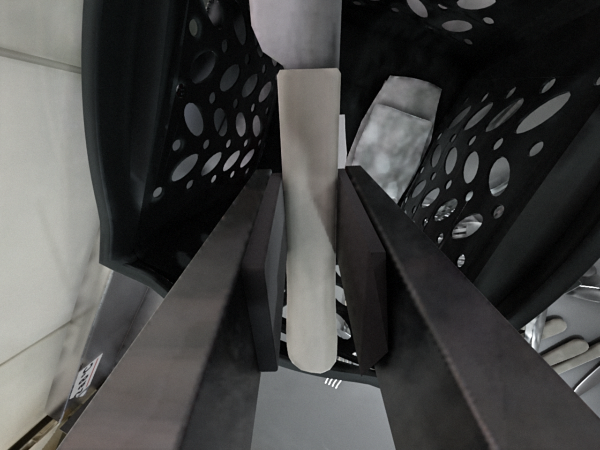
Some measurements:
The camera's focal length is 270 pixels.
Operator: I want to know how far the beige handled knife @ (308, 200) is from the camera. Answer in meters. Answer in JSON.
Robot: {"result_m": 0.067}
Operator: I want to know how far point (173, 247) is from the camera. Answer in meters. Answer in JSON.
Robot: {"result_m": 0.214}
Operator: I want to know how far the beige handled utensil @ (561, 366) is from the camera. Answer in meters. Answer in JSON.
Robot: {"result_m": 0.326}
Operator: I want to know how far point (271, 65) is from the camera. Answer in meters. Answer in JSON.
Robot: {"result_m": 0.257}
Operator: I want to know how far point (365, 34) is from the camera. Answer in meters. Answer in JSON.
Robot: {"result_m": 0.266}
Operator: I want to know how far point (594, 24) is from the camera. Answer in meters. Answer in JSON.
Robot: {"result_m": 0.132}
